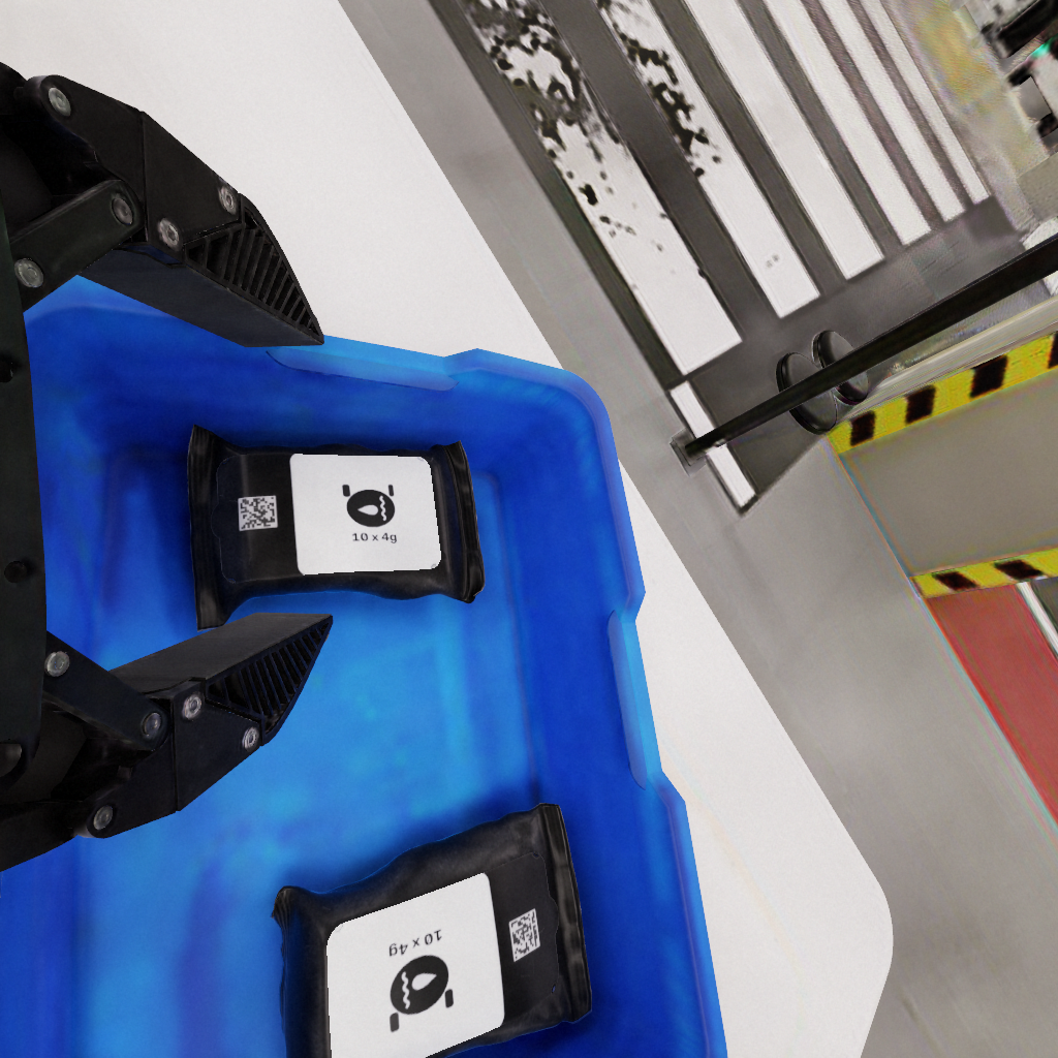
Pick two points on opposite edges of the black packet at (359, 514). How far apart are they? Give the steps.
Physical size ≈ 12.8 cm
Opposite edges: (190, 528), (475, 505)
Size in the image = sqrt((475 - 190)^2 + (528 - 505)^2) = 286 px
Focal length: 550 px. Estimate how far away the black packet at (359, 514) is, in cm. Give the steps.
Depth = focal length * physical size / size in the image = 550 * 12.8 / 286 = 24.6 cm
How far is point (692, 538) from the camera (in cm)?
153.2
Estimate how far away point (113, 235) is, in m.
0.094
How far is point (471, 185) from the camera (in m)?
1.465
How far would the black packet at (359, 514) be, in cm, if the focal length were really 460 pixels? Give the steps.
Depth = focal length * physical size / size in the image = 460 * 12.8 / 286 = 20.6 cm
